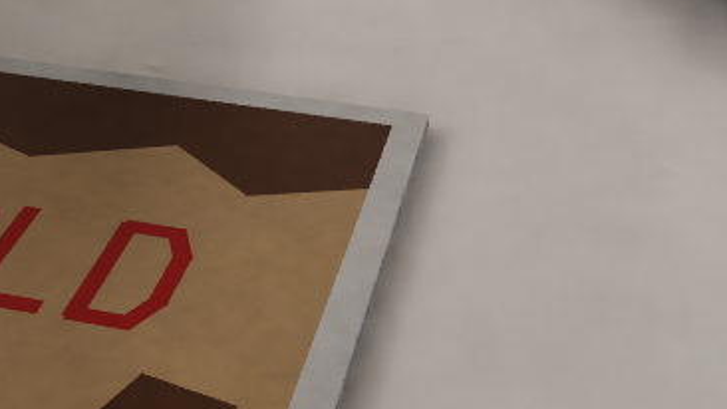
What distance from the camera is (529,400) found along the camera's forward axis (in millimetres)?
183

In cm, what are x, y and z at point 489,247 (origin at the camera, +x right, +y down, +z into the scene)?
(2.2, 0.7, 21.3)

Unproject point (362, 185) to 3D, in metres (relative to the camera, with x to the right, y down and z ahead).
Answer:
(0.000, -0.004, 0.221)

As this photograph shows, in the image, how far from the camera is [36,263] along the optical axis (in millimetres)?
199

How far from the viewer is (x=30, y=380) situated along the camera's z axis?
17.7 cm

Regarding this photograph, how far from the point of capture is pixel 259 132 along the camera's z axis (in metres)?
0.235

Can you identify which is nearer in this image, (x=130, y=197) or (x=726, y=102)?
(x=130, y=197)

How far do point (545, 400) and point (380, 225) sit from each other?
4.5cm

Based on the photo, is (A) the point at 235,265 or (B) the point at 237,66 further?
(B) the point at 237,66

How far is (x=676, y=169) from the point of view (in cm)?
23.5

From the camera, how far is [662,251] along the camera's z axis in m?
0.214

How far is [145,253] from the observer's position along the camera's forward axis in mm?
202

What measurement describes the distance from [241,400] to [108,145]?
7.4cm

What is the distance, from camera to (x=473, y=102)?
254mm

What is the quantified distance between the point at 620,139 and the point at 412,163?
4.6 centimetres

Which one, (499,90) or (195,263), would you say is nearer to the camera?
(195,263)

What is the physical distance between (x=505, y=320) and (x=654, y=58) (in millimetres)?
101

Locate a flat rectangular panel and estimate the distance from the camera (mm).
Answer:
(94,348), 183 mm
